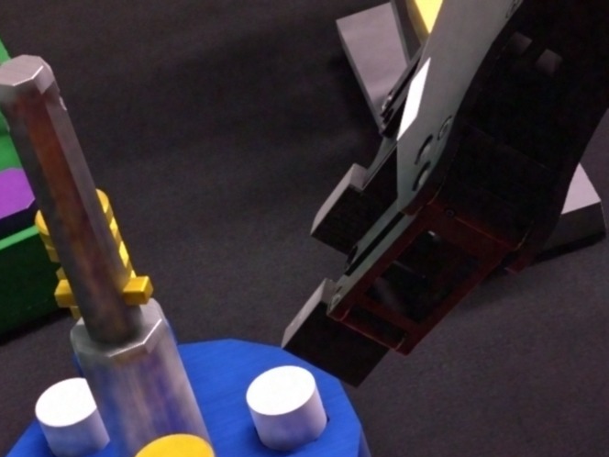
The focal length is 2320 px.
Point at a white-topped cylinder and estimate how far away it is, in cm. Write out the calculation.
Pixel: (286, 398)
Endpoints: (273, 368), (299, 447)
Size in the image = √((299 - 273)² + (447 - 368)²) = 83 px
Physical size ≈ 2.2 cm
Distance from the camera = focal length · physical size / size in the image = 2320 · 2.2 / 83 = 61.5 cm
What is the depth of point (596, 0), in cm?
41.1
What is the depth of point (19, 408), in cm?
67.0
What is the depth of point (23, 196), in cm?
70.9
